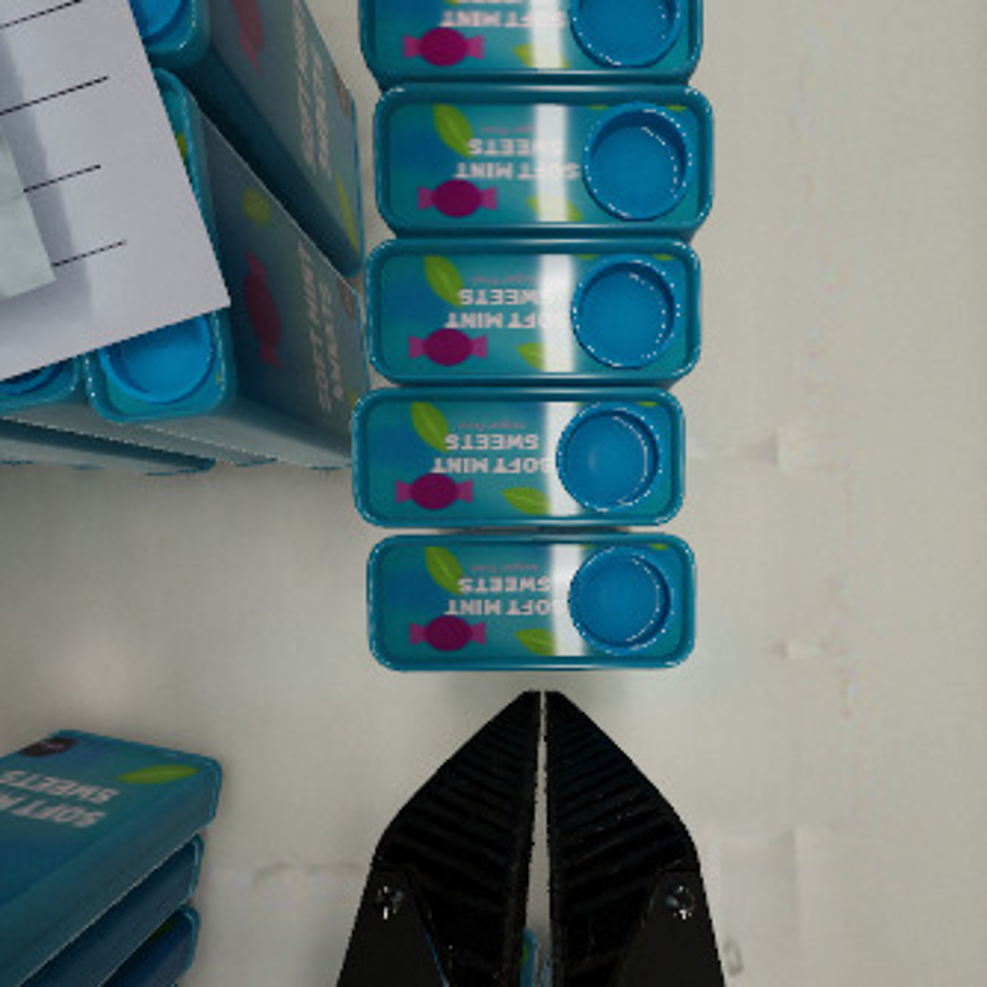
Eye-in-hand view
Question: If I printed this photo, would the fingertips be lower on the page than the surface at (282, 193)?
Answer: yes

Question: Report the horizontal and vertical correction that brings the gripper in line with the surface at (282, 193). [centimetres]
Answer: left: 9.1 centimeters; up: 12.8 centimeters

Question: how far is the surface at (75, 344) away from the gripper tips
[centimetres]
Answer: 14.7 centimeters

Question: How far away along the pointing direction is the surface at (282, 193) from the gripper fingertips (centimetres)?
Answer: 10.9 centimeters

